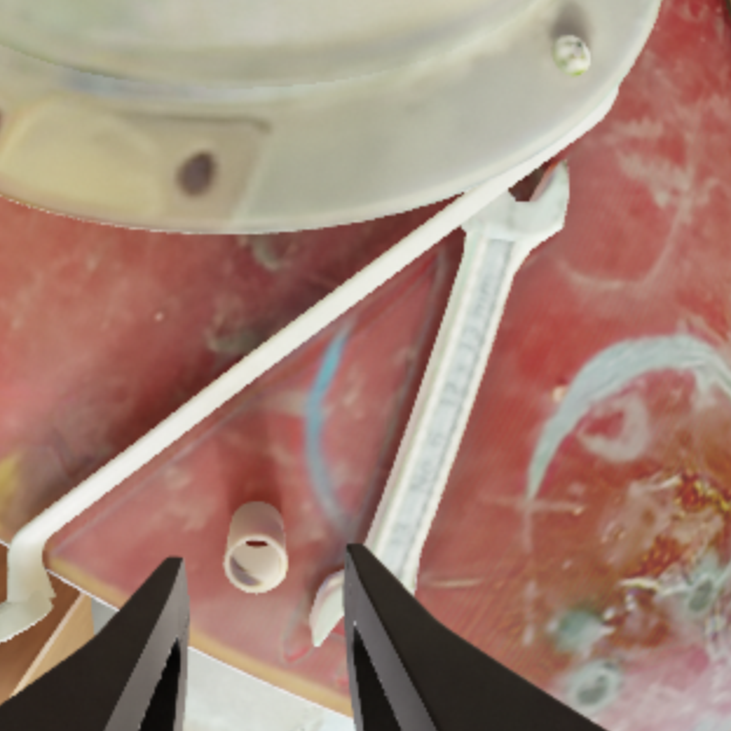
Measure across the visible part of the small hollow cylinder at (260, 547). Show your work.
Physical size ≈ 1.2 cm
Edges: (227, 547), (285, 547)
Size in the image = 285 - 227 = 58 px
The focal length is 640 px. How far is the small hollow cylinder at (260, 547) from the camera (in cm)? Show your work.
Depth = focal length * physical size / size in the image = 640 * 1.2 / 58 = 13.2 cm
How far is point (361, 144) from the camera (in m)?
0.102
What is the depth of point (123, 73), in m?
0.093
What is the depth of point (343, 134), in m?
0.102
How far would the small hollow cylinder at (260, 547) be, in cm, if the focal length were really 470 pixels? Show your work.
Depth = focal length * physical size / size in the image = 470 * 1.2 / 58 = 9.7 cm
